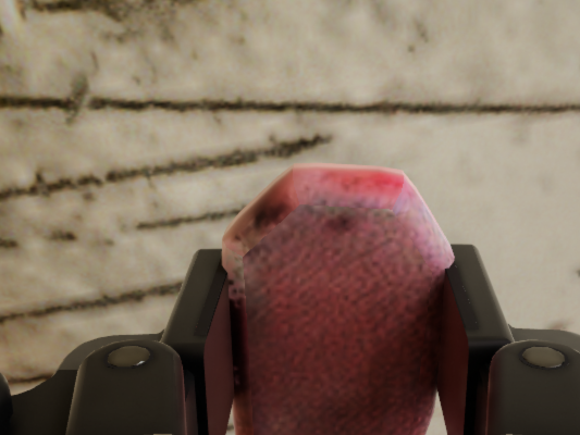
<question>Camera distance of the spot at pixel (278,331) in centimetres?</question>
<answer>Depth: 12.5 centimetres.</answer>
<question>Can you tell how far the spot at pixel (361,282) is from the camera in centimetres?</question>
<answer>12.2 centimetres or so.</answer>
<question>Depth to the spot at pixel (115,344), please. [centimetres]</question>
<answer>Maybe 9.7 centimetres.</answer>
